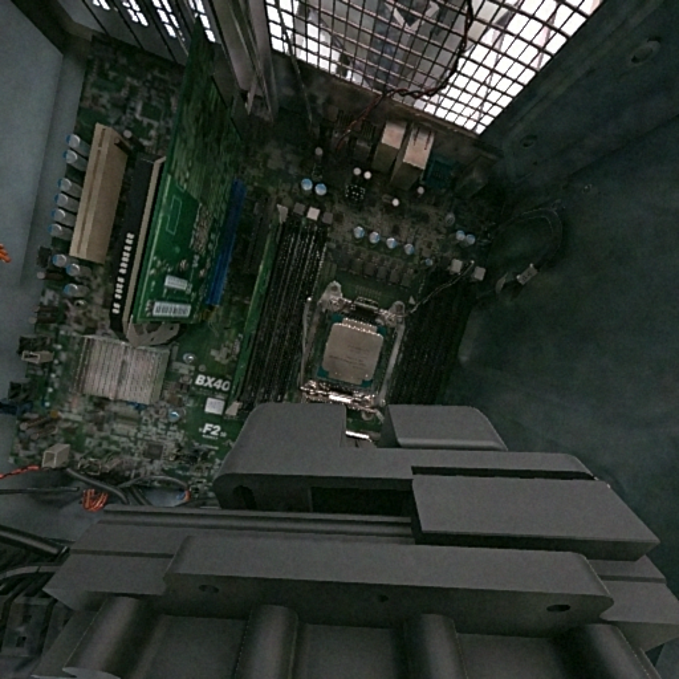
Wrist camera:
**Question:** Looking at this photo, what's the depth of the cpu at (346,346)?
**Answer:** It's 18.9 centimeters away.

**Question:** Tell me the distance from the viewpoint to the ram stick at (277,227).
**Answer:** Depth: 16.1 centimeters.

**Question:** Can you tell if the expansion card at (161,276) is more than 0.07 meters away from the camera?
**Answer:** Yes.

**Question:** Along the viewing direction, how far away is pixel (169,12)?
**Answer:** Pixel (169,12) sits about 13.0 centimeters away.

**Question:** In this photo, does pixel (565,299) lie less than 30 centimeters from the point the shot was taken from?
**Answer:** Yes.

